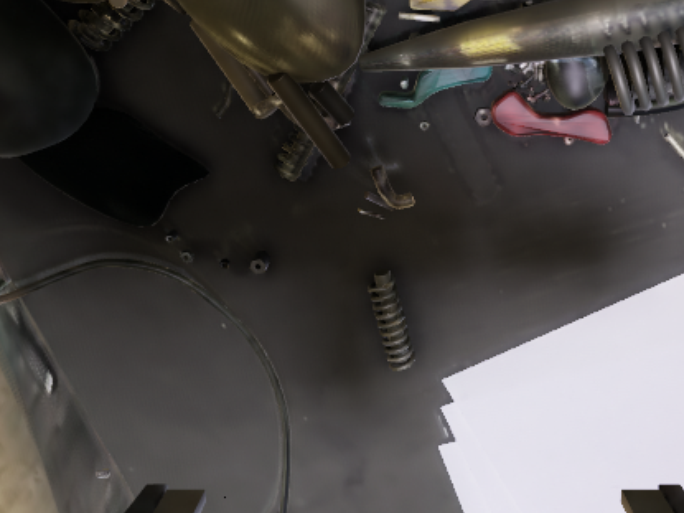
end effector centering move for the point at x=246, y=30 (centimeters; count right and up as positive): -5.4, 10.2
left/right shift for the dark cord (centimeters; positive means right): -10.0
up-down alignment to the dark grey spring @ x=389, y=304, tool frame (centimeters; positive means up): -1.8
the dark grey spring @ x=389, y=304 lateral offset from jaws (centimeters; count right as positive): -1.1
